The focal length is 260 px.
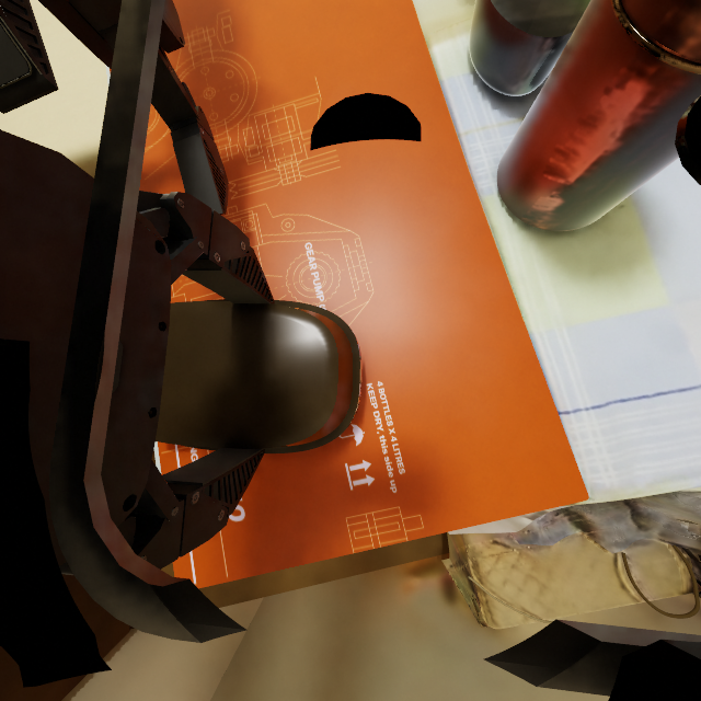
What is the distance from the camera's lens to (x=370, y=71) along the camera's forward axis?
0.942ft

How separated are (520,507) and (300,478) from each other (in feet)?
0.62

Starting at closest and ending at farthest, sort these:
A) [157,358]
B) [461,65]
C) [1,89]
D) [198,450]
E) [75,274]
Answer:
[75,274], [157,358], [1,89], [198,450], [461,65]

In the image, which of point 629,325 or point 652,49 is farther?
point 629,325

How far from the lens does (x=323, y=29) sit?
0.30 meters

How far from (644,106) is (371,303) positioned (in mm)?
198

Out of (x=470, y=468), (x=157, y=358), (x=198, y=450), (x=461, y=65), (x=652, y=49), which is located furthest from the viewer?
(x=461, y=65)

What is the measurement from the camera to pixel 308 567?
0.92 meters

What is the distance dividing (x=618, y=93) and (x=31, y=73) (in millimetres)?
272

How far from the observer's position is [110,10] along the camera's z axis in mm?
158

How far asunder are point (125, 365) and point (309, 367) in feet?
0.37

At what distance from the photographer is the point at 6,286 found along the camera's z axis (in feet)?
0.14

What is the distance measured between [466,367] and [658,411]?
16.1 cm

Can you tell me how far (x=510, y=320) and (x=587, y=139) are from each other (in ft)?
0.43

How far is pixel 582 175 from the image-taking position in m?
0.19

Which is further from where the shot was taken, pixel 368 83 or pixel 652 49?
pixel 368 83

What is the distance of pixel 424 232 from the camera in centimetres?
25.9

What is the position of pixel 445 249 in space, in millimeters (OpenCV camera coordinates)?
(92, -98, 255)

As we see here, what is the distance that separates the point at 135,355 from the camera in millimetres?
68

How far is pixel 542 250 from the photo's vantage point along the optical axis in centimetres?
25.0

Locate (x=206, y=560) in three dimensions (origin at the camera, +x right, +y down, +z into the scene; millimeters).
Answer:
(-131, 191, 241)

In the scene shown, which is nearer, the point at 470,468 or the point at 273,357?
the point at 273,357

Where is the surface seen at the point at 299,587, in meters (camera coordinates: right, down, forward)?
(-0.175, 0.817, 0.910)
